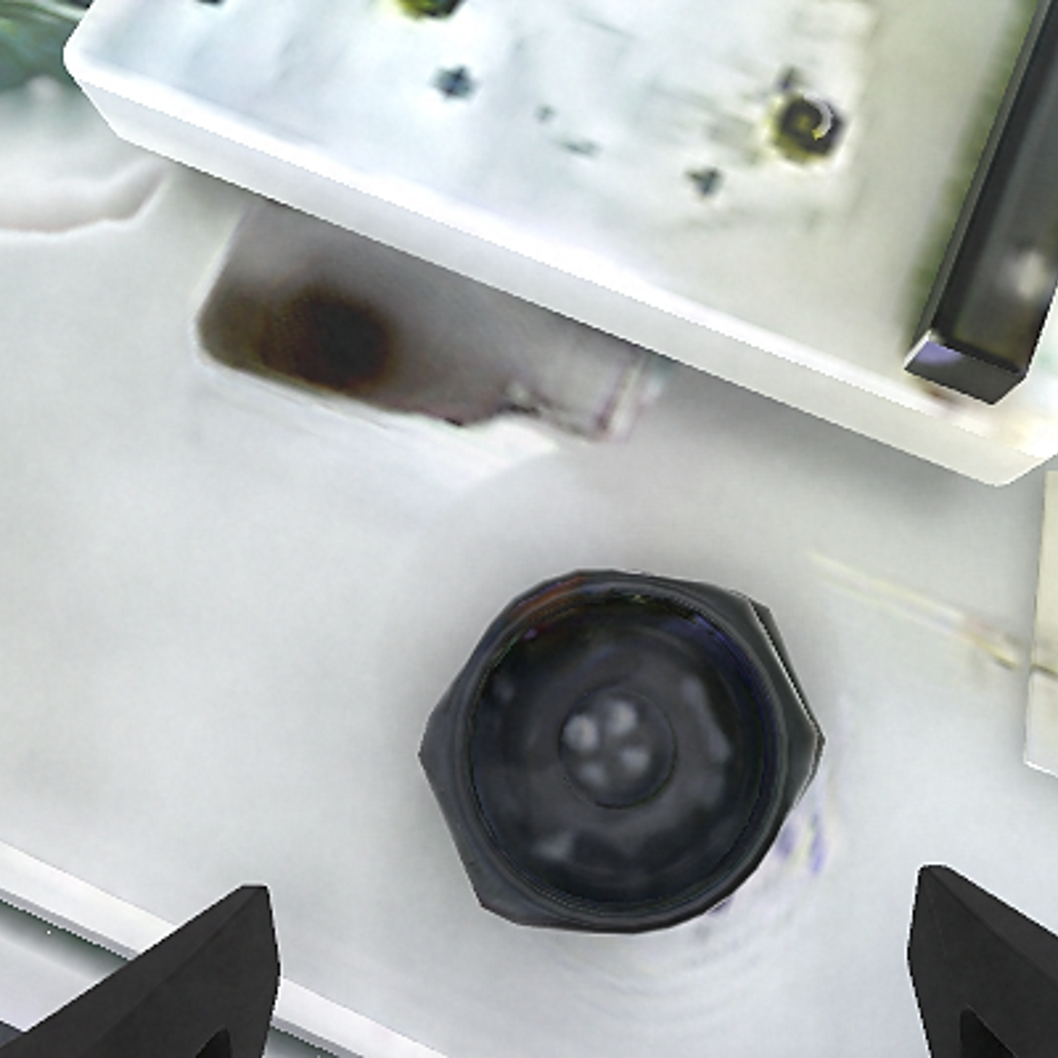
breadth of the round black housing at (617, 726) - 5.1 cm
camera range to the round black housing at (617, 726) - 13.8 cm
